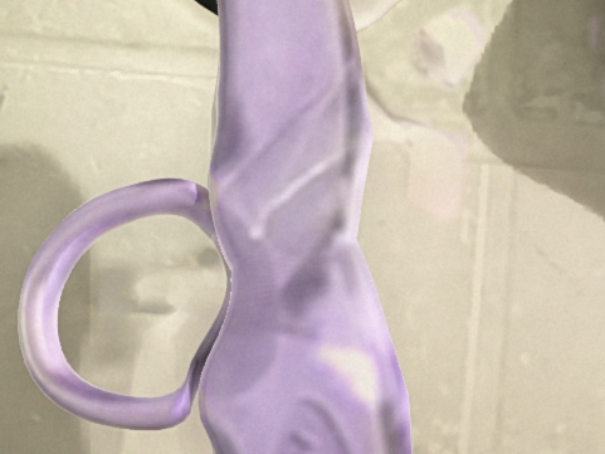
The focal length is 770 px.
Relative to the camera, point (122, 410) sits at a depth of 4 inches.
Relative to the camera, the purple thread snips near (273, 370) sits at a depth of 4 inches.
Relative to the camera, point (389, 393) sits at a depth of 4 inches.
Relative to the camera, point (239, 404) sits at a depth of 4 inches.
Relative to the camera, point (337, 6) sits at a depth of 4 inches.
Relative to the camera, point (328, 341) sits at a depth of 4 inches.
